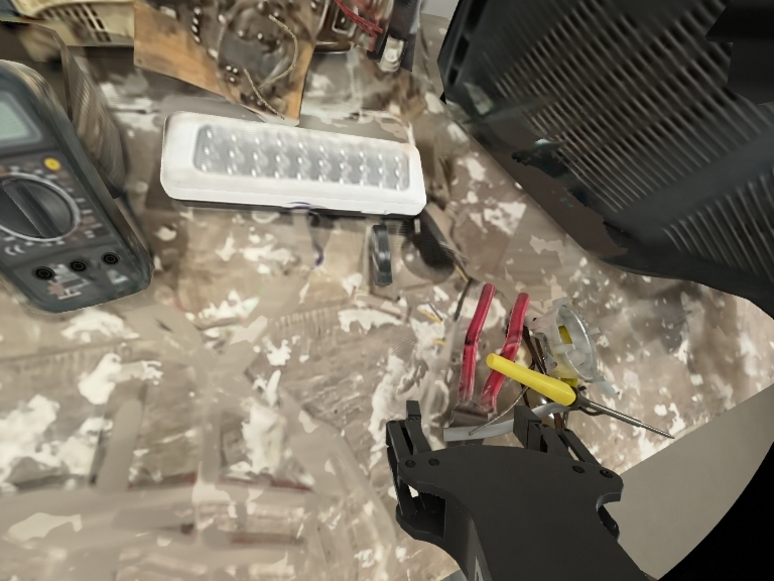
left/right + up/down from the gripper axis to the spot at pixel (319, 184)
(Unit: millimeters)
Shift 119 millimeters left and 180 millimeters up.

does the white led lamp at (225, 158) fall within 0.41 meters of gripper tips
Yes

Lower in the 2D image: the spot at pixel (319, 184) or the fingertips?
In the 2D image, the fingertips appear lower than the spot at pixel (319, 184).

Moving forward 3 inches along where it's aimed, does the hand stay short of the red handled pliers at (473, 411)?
Yes

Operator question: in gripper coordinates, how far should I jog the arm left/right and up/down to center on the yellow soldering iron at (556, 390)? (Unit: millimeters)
Move 114 millimeters right and 23 millimeters down.

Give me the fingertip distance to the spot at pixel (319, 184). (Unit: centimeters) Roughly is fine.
Approximately 24 centimeters.

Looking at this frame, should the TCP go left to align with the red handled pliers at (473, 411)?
No

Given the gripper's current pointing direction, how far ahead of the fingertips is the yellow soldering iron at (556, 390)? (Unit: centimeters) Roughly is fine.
Roughly 10 centimeters ahead of the tips.

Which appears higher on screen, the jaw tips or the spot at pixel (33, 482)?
In the image, the jaw tips appear higher than the spot at pixel (33, 482).

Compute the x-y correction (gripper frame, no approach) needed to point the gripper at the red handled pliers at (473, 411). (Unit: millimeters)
Move 33 millimeters right and 45 millimeters down.

